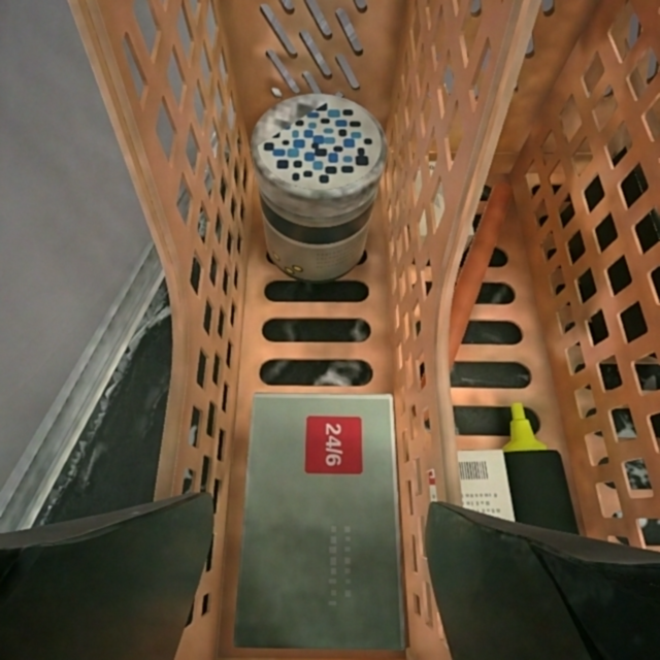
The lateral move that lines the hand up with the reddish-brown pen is 76mm right.
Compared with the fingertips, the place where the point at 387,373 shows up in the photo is higher.
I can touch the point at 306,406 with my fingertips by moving 3mm left, 20mm up and 7mm forward.
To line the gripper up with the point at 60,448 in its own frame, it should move 152mm left and 88mm down.
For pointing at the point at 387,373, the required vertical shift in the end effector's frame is down.
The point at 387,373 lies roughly 122mm from the fingertips.
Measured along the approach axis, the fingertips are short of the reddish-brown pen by 139mm.
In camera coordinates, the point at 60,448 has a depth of 248mm.
